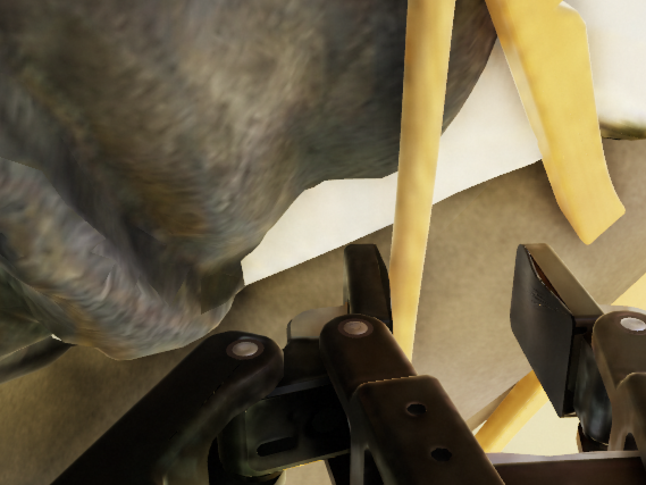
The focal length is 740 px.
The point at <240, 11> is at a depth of 16.1 centimetres.
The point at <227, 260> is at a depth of 25.3 centimetres.
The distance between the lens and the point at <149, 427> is 9.8 centimetres.
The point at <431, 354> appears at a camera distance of 28.1 centimetres.
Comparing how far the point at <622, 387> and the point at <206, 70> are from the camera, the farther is the point at <206, 70>.
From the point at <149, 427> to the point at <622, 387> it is 6.6 centimetres.
